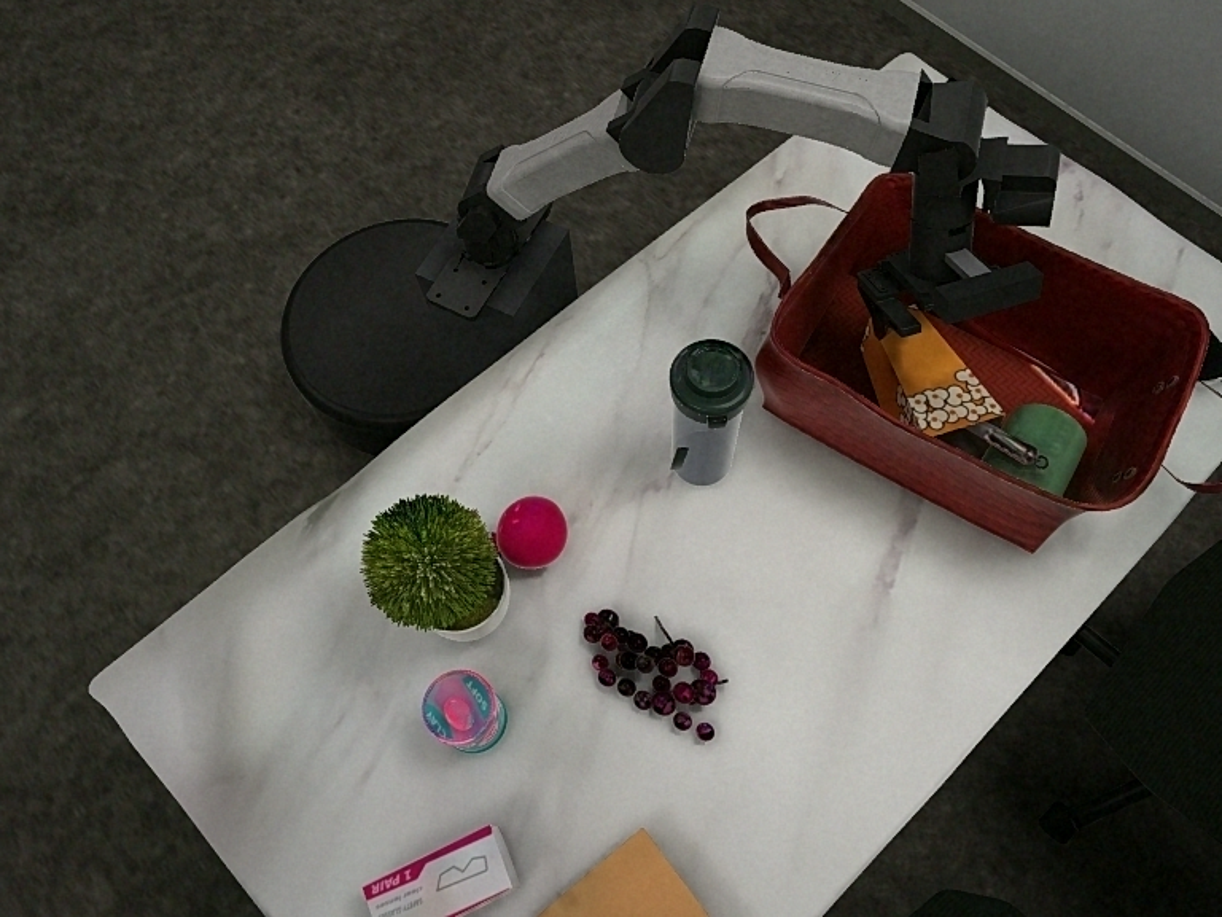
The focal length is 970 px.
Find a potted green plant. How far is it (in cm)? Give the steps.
Position in the image: (439, 538)
Edges: (367, 592), (492, 550)
Apparent size = sqrt((492 - 367)^2 + (592 - 550)^2) = 132 px
Actual size ≈ 11.4 cm
Distance from the camera = focal length * actual size / apparent size = 970 * 11.4 / 132 = 83.8 cm
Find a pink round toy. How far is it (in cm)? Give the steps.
Position in the image: (537, 519)
Edges: (515, 565), (548, 499)
Apparent size = sqrt((548 - 515)^2 + (565 - 499)^2) = 74 px
Actual size ≈ 7.6 cm
Distance from the camera = focal length * actual size / apparent size = 970 * 7.6 / 74 = 99.6 cm
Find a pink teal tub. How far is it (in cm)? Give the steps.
Position in the image: (463, 701)
Edges: (437, 740), (491, 686)
Apparent size = sqrt((491 - 437)^2 + (740 - 686)^2) = 76 px
Actual size ≈ 6.7 cm
Distance from the camera = focal length * actual size / apparent size = 970 * 6.7 / 76 = 85.5 cm
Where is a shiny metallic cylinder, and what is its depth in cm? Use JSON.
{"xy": [1030, 457], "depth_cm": 95.0}
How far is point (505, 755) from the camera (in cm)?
96.2
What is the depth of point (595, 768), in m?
0.95
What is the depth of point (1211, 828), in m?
1.18
